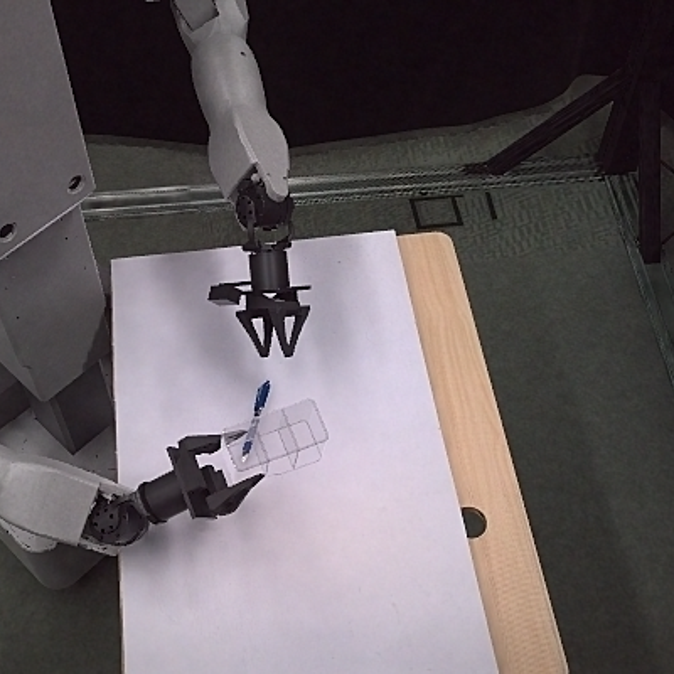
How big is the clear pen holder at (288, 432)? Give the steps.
Physical span ≈ 14.0 cm
Edge pixels: (224, 461), (325, 426)
Apparent span = √((325 − 224)² + (461 − 426)²) = 107 px
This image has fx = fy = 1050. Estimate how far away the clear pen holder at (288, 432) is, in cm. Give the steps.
Depth = focal length × physical span / apparent span = 1050 × 14.0 / 107 = 137.4 cm
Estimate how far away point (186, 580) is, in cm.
148.6
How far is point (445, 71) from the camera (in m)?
2.64
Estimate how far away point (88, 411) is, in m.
2.01
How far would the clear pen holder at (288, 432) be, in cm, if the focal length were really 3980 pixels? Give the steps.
Depth = focal length × physical span / apparent span = 3980 × 14.0 / 107 = 520.7 cm
